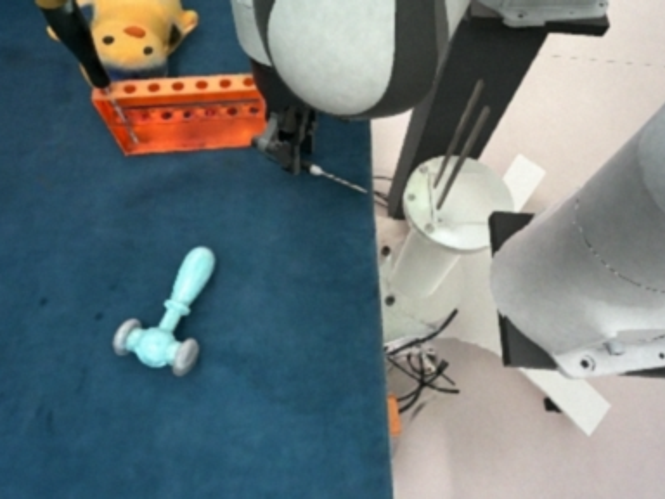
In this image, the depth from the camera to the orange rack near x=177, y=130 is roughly 54 cm.
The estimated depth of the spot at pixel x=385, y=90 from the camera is 20 cm.
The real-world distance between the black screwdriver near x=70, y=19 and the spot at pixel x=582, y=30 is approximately 67 cm.
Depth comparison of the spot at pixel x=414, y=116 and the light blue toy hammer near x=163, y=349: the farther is the spot at pixel x=414, y=116.
